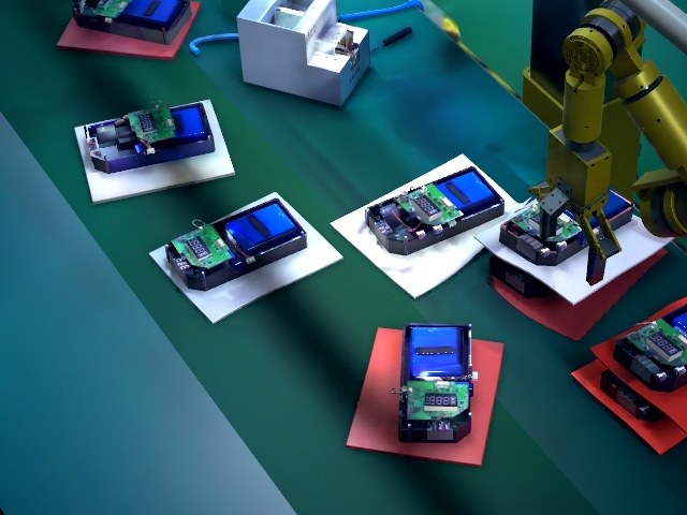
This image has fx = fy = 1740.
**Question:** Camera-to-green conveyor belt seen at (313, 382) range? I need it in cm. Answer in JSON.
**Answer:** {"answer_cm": 250}

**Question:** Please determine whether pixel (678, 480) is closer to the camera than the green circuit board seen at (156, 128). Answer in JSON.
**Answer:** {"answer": true}

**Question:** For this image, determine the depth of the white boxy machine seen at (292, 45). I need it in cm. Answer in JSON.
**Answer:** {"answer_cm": 287}

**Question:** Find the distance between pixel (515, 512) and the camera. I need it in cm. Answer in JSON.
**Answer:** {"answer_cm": 232}

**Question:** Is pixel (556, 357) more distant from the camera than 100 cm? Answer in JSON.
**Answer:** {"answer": true}

